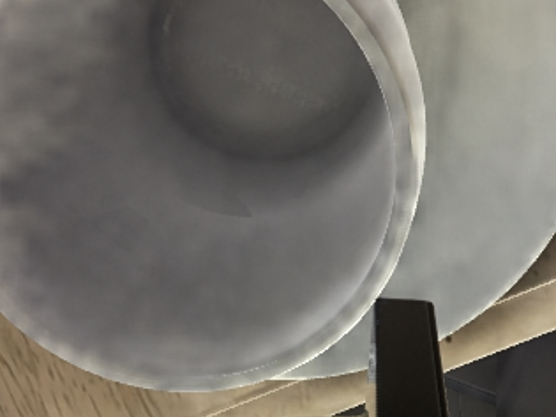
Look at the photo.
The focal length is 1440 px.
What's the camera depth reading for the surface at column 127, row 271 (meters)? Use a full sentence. From where the picture was taken, the surface at column 127, row 271 is about 0.324 m away.
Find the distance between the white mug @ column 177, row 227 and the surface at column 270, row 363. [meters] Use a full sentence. As the crow flies, the white mug @ column 177, row 227 to the surface at column 270, row 363 is 0.073 m.
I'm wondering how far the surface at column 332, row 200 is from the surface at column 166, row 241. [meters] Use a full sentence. The surface at column 166, row 241 and the surface at column 332, row 200 sit about 0.041 m from each other.
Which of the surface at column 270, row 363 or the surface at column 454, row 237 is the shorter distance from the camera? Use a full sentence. Comparing the surface at column 270, row 363 and the surface at column 454, row 237, the smaller distance from the camera belongs to the surface at column 270, row 363.
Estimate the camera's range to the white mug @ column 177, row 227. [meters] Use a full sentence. The white mug @ column 177, row 227 sits 0.346 m from the camera.
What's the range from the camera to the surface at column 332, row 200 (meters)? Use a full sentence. The distance from the camera to the surface at column 332, row 200 is 0.348 m.
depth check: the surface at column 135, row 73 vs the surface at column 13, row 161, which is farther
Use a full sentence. Checking the surface at column 135, row 73 against the surface at column 13, row 161, the farther from the camera turns out to be the surface at column 135, row 73.
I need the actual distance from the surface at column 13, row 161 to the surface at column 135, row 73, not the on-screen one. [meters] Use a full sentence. A straight line from the surface at column 13, row 161 to the surface at column 135, row 73 would be 0.065 m long.
